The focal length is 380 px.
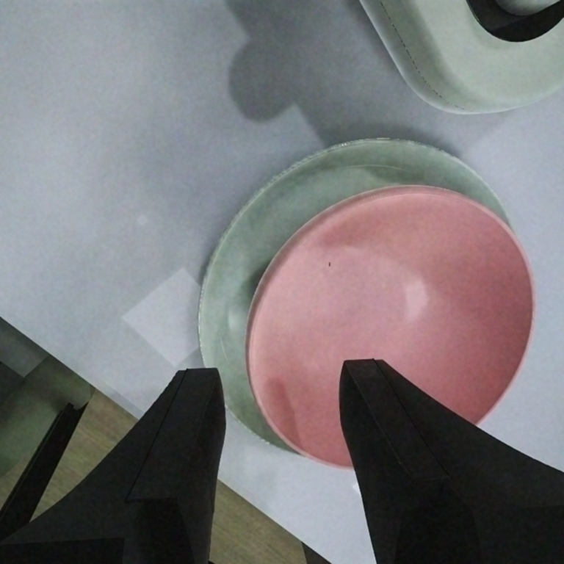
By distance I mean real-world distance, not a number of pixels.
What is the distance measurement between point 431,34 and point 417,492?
144mm

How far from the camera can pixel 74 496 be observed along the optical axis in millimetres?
64

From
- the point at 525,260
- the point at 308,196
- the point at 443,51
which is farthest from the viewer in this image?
the point at 308,196

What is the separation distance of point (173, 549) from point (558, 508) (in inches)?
2.42

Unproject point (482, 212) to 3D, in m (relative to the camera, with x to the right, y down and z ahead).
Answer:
(0.080, -0.028, 0.153)

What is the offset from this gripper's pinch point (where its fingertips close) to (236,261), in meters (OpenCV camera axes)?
(-0.023, -0.045, 0.077)

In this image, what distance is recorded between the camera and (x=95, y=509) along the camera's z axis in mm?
60

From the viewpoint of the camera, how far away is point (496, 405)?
18.2 cm

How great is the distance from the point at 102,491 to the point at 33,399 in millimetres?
712

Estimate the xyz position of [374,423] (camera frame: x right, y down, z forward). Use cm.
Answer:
(2.0, 3.1, 8.5)

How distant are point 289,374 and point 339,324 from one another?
39 millimetres

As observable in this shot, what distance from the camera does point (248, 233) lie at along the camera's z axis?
7.67 inches

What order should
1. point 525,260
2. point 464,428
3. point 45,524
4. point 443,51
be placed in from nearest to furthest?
point 45,524, point 464,428, point 443,51, point 525,260

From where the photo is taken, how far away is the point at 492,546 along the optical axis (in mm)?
53

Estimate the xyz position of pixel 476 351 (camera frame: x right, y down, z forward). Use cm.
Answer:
(10.1, 3.6, 19.8)

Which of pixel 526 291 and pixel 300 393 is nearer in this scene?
pixel 526 291

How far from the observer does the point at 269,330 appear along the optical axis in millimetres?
187

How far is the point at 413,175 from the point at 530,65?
2.70 inches

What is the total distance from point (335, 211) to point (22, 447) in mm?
770

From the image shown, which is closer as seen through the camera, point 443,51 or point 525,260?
point 443,51

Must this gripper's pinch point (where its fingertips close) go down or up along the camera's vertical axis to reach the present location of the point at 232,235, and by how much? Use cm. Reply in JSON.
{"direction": "up", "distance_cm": 5.7}

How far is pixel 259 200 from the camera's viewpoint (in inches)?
7.29

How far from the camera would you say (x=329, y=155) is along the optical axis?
18.1 centimetres

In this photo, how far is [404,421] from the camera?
0.270 feet

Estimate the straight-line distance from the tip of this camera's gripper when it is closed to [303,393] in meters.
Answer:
0.082

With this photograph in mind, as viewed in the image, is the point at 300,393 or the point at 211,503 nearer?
the point at 211,503

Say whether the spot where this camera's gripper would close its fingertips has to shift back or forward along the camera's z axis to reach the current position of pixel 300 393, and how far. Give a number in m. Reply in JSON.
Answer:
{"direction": "forward", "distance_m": 0.077}
